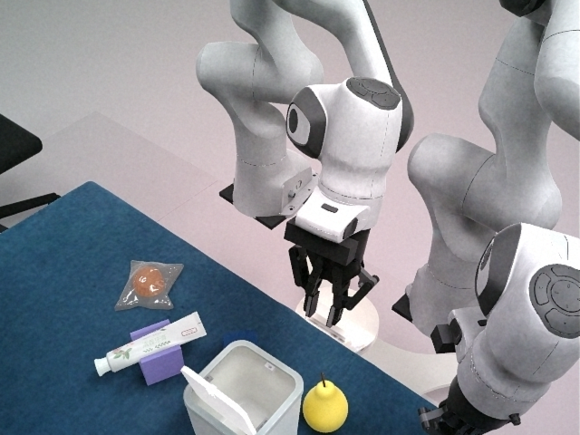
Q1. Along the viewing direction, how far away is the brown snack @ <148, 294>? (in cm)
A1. ~129.1 centimeters

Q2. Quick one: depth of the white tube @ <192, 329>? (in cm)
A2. ~116.2 centimeters

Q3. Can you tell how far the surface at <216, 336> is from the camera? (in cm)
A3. ~124.2 centimeters

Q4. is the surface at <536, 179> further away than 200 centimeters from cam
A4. No

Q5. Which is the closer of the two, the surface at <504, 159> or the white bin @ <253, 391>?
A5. The surface at <504, 159>

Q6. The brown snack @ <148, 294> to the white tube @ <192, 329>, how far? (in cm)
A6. ~17.5 centimeters

